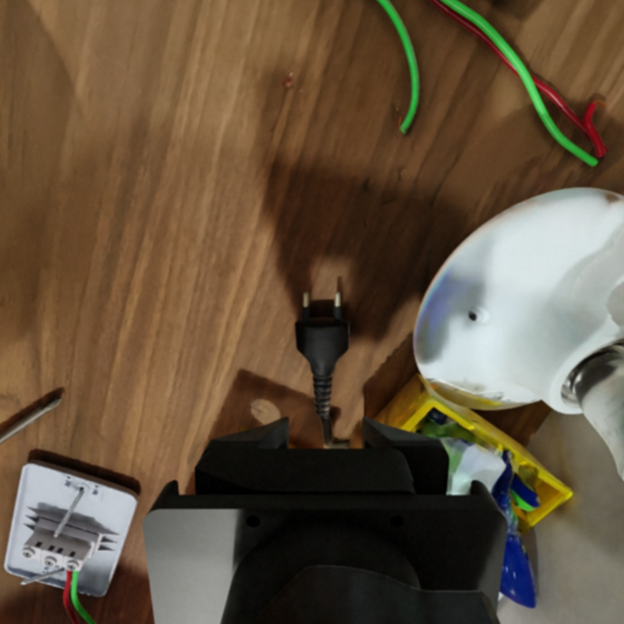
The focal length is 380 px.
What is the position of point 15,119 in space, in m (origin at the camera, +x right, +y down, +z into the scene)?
(-0.152, -0.099, 0.204)

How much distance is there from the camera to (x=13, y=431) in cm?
26.2

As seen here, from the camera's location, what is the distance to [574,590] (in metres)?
0.20

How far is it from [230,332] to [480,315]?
14.6 centimetres

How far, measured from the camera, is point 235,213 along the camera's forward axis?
0.709 ft

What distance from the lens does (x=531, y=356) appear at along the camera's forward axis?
0.17 m

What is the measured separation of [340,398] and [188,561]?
0.16 m

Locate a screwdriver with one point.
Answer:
[24, 422]

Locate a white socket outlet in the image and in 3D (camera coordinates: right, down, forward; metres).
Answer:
(92, 540), at (-0.164, 0.172, 0.291)

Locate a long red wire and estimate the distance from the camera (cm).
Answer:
(445, 8), 17.6 cm

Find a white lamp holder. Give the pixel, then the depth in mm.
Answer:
[501,327], 179 mm

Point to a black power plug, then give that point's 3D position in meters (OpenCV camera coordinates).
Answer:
(315, 336), at (0.003, 0.014, 0.224)

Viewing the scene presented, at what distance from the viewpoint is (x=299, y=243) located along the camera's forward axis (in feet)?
0.72

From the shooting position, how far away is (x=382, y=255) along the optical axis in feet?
0.73

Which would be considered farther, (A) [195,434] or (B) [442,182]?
(A) [195,434]

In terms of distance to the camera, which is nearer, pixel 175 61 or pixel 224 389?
pixel 175 61

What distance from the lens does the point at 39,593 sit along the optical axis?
1.098 feet

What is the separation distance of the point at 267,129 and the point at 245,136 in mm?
12

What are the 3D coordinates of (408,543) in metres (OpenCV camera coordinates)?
(0.028, 0.066, 0.106)

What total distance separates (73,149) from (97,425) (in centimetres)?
17.7

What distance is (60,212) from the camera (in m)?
0.22

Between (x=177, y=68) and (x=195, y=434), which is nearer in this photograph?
(x=177, y=68)
